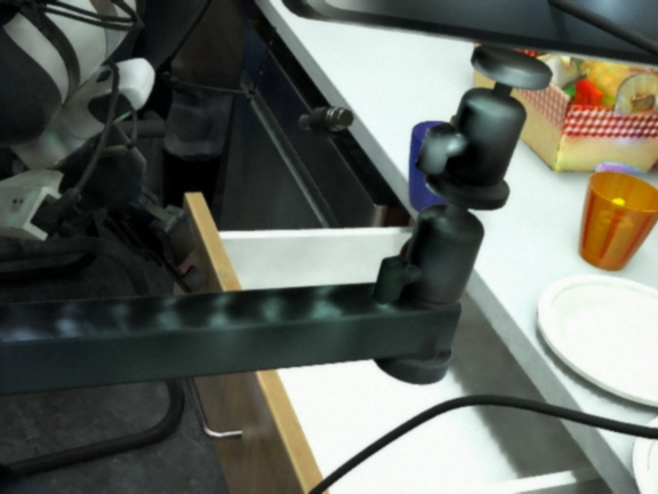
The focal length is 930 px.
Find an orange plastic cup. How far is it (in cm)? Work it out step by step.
Position in the image: (626, 224)
Opposite edges: (591, 265), (635, 177)
Span in pixels = sqrt((635 - 591)^2 + (265 - 177)^2) = 98 px
Actual span: about 10.2 cm
Distance from the camera = focal length * actual span / span in pixels = 930 * 10.2 / 98 = 96.8 cm
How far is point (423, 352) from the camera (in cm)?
37.5
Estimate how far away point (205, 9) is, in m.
1.39
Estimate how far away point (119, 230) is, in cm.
83.8
